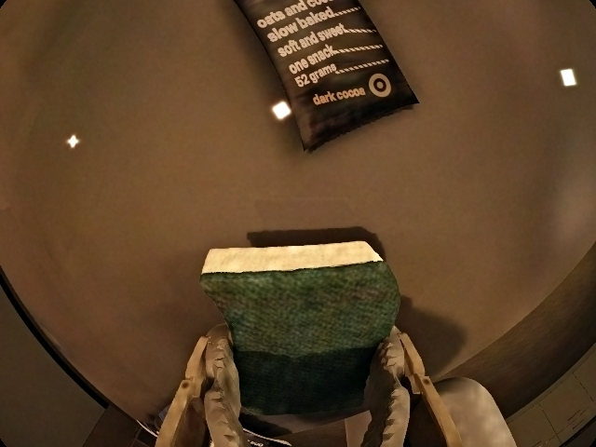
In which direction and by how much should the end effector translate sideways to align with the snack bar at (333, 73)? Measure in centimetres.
1.5cm right.

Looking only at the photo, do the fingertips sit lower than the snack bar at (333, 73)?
Yes.

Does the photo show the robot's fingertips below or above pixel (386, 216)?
Below.

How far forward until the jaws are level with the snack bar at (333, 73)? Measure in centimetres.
2.9cm.

